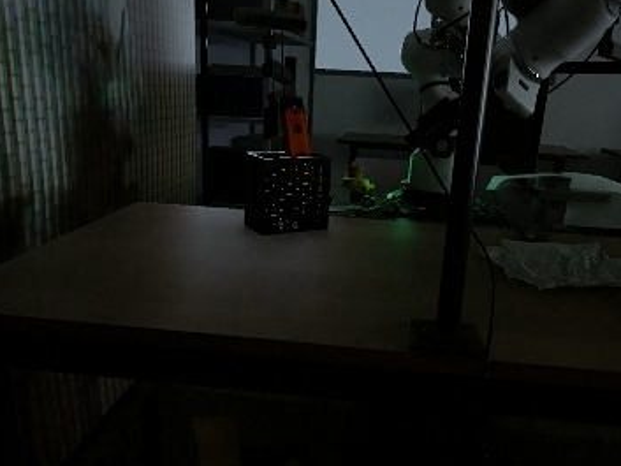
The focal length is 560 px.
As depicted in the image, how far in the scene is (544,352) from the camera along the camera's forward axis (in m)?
0.591

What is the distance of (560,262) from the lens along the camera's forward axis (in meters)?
0.877

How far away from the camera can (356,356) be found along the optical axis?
0.588 meters

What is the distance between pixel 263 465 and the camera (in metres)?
1.528

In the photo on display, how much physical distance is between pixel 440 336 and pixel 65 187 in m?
1.072

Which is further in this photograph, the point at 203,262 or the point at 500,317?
the point at 203,262

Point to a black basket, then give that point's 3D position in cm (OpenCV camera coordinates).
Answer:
[255, 222], at (-9.7, -1.8, 101.4)

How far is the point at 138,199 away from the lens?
1.756 m

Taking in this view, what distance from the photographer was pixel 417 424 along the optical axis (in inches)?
64.24

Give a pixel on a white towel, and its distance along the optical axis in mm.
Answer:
(518,257), 903 mm

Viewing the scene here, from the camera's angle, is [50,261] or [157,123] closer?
[50,261]

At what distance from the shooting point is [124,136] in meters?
1.630

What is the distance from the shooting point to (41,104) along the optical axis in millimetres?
1246

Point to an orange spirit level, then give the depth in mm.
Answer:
(287,108), 1052 mm

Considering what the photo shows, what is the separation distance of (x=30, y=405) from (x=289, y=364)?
0.922 m

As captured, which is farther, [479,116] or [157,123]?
[157,123]

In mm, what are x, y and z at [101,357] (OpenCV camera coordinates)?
(-238, 143, 643)

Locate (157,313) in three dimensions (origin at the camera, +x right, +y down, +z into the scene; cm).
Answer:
(-17.6, 9.4, 65.1)

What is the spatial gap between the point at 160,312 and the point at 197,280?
0.373 ft

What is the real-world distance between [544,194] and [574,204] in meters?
0.093
